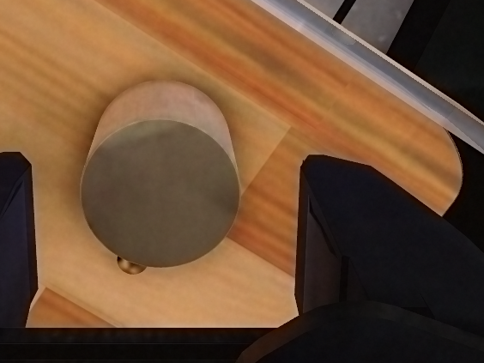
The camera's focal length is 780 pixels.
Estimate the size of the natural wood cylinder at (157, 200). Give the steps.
Physical size: about 3.8 cm
Endpoints: (136, 264), (195, 87)
Apparent size = sqrt((195 - 136)^2 + (264 - 87)^2) = 187 px
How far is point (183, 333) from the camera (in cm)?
8.8
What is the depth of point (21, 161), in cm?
12.0
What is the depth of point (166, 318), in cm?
17.9
